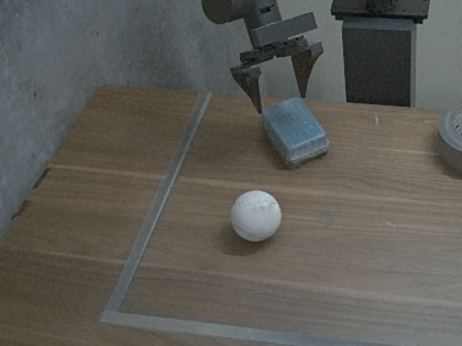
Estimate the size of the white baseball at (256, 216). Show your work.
Physical size ≈ 7.2 cm
Edge pixels: (256, 191), (256, 241)
Apparent size = 241 - 191 = 50 px
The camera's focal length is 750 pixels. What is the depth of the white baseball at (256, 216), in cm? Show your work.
Depth = focal length * physical size / apparent size = 750 * 7.2 / 50 = 108.0 cm
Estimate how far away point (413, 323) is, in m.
1.001
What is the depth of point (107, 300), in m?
1.067
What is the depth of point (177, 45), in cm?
178.6
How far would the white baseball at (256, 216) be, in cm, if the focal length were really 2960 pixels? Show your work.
Depth = focal length * physical size / apparent size = 2960 * 7.2 / 50 = 426.2 cm
